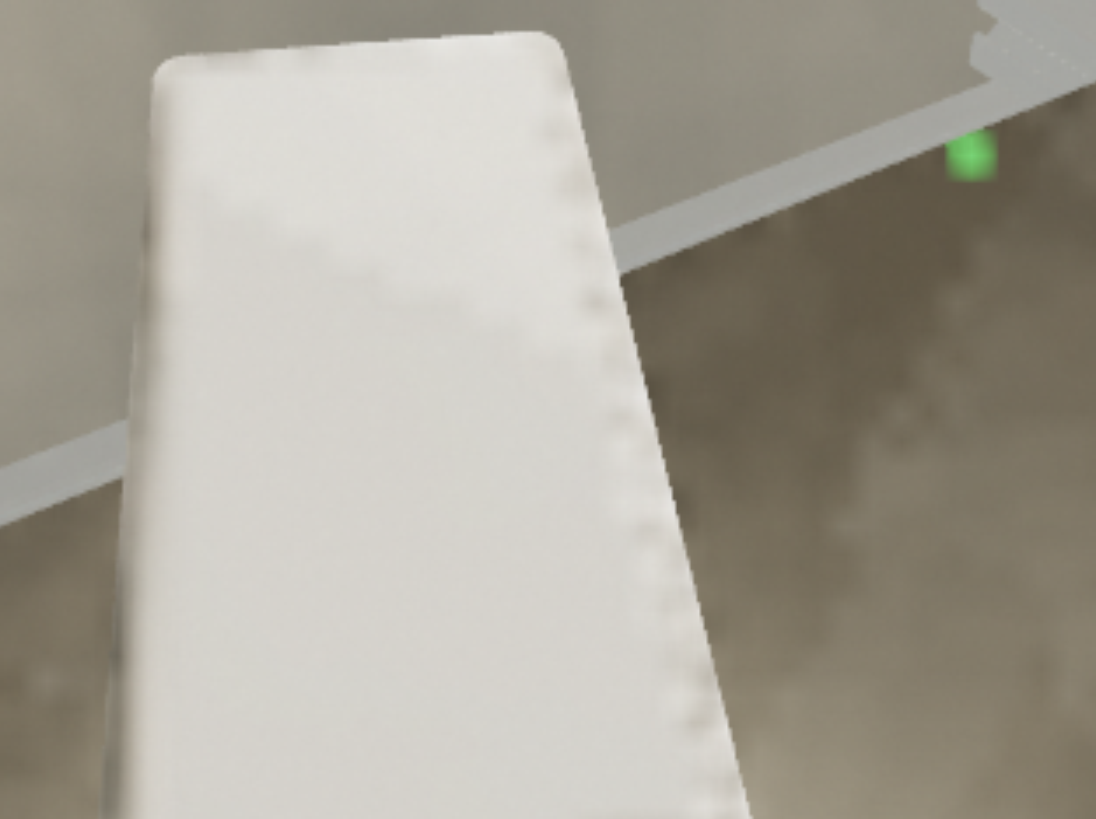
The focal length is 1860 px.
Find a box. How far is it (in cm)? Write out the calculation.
Pixel: (306, 789)
Opposite edges: (112, 635), (707, 635)
Size in pixels = 707 - 112 = 595 px
Actual size: about 5.0 cm
Depth = focal length * actual size / size in pixels = 1860 * 5.0 / 595 = 15.6 cm
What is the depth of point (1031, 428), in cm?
36.5
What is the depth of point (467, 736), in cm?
14.8
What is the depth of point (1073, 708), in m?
0.31
